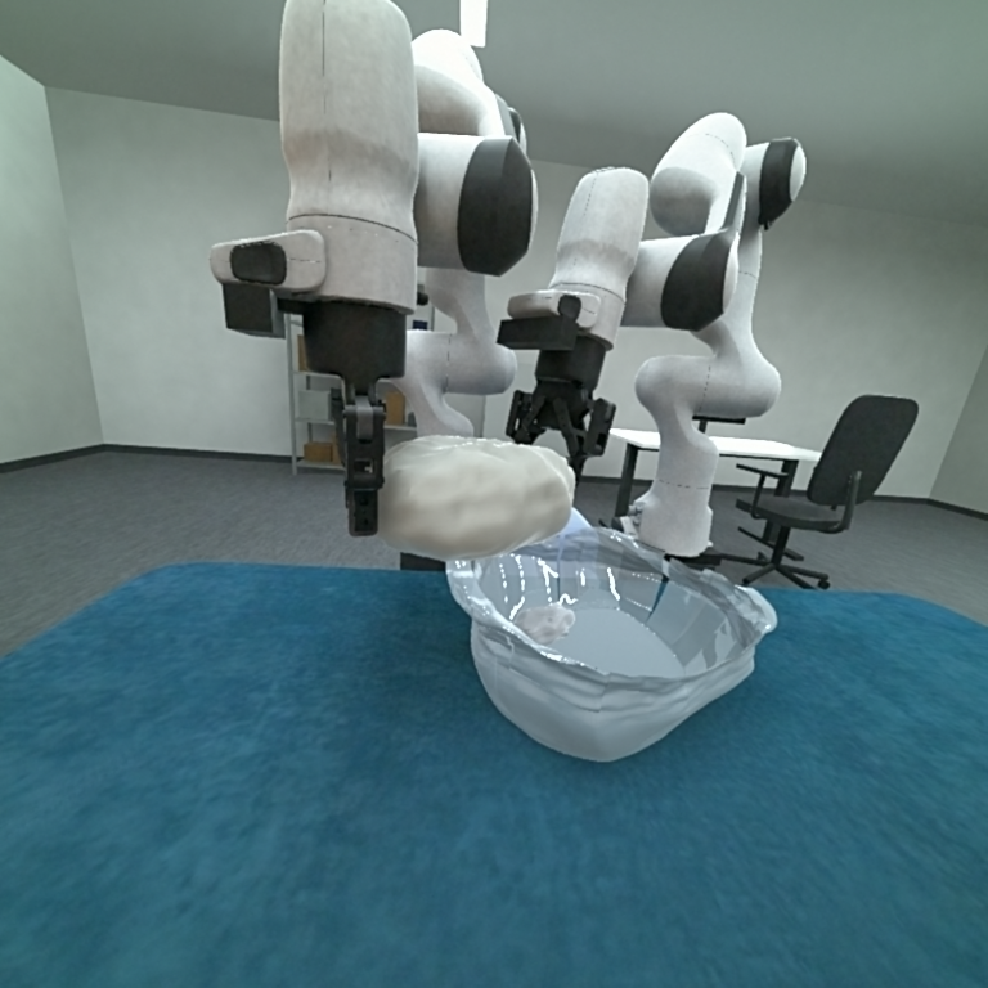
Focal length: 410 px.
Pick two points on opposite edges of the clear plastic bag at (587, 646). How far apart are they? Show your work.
Real size: about 31.3 cm
Edge pixels: (478, 674), (766, 601)
Size in pixels = sqrt((766 - 478)^2 + (674 - 601)^2) = 297 px
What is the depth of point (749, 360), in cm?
73.8
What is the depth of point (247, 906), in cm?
25.4
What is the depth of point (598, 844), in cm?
30.6
